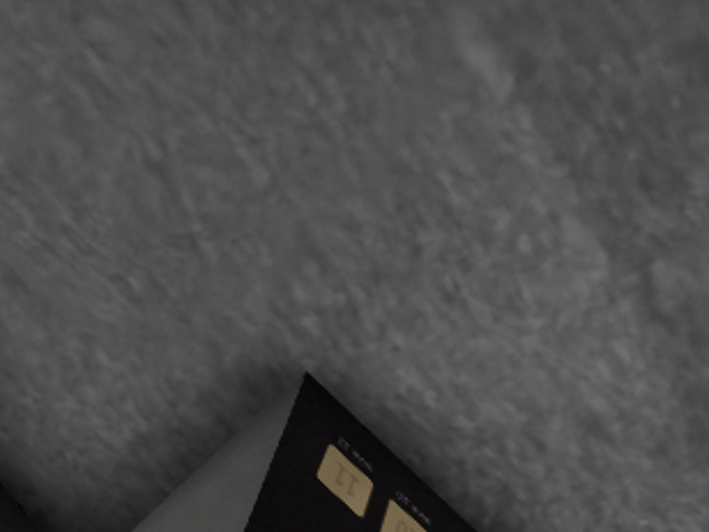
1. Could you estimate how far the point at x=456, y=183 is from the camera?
20.4 centimetres
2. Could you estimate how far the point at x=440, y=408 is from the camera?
21.9 centimetres
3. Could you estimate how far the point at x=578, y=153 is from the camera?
19.9 centimetres
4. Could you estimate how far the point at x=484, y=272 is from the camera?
20.9 centimetres
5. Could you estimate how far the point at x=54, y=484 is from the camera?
24.5 centimetres
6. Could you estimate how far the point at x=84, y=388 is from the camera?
23.3 centimetres
